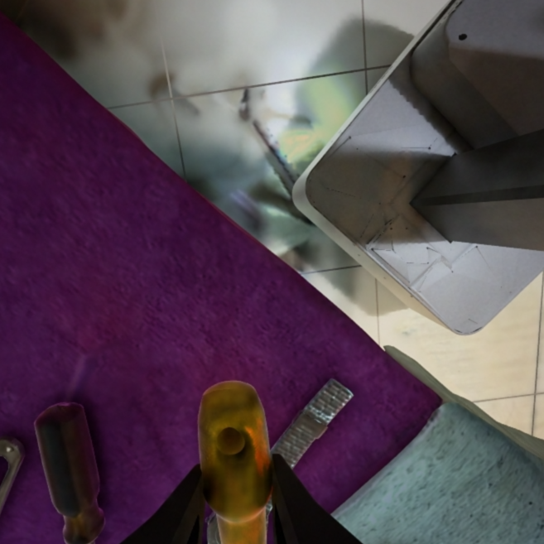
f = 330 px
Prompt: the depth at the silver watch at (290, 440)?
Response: About 17.2 centimetres.

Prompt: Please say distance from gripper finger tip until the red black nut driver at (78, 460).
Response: About 9.2 centimetres.

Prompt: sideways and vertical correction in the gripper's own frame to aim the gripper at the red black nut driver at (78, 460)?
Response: 7.8 centimetres to the left, 2.8 centimetres down.

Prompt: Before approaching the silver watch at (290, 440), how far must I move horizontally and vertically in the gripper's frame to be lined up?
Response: 2.5 centimetres to the right, 2.9 centimetres down.

